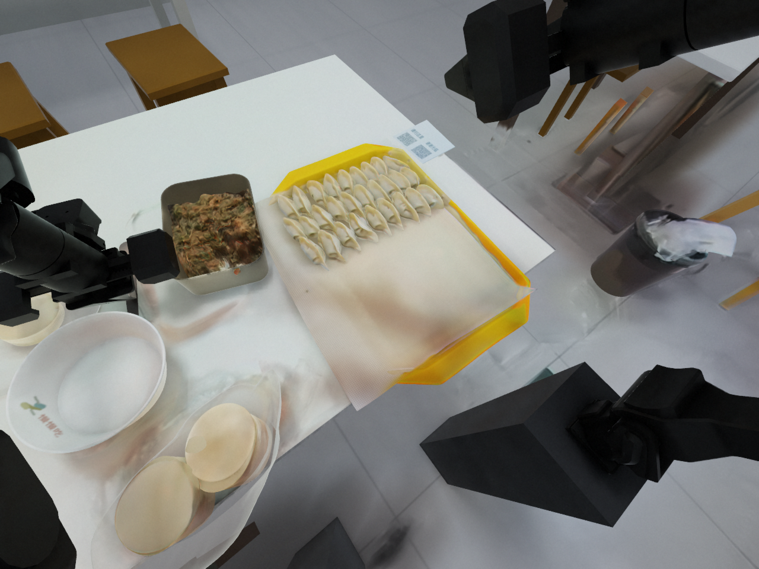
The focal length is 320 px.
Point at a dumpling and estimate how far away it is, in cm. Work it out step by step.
Location: (387, 206)
Edges: (378, 198), (403, 230)
Size in pixels = √((403 - 378)² + (230 - 198)²) = 41 px
Real size ≈ 6.9 cm
Distance from the camera = focal length × real size / size in pixels = 320 × 6.9 / 41 = 53.9 cm
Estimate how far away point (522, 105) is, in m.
0.205
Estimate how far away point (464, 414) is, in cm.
91.4
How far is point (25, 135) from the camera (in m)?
1.035
